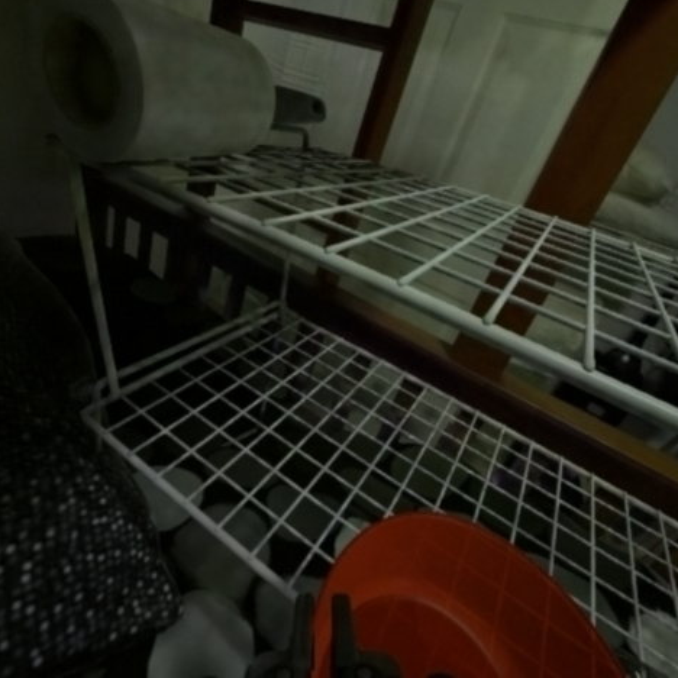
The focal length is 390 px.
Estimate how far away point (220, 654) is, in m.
0.284
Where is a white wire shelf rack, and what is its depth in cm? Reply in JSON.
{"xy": [210, 526], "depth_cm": 23.9}
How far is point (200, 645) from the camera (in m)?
0.289
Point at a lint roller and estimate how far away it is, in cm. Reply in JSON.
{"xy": [141, 49], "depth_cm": 13.9}
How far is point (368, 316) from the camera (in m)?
0.626
